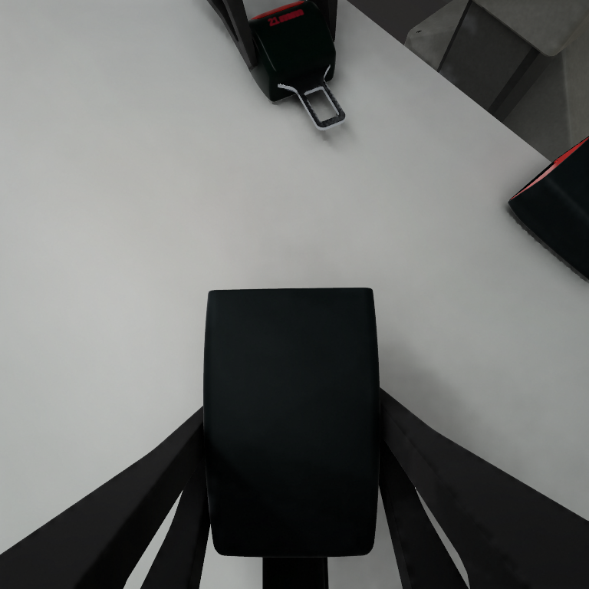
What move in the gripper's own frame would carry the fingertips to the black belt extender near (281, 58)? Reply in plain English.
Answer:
To get to the black belt extender near (281, 58): 0.6 cm to the left, 12.7 cm up and 14.5 cm forward.
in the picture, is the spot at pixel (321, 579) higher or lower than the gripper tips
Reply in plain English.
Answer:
In the picture, the spot at pixel (321, 579) appears lower than the gripper tips.
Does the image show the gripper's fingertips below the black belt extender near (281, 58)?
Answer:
Yes.
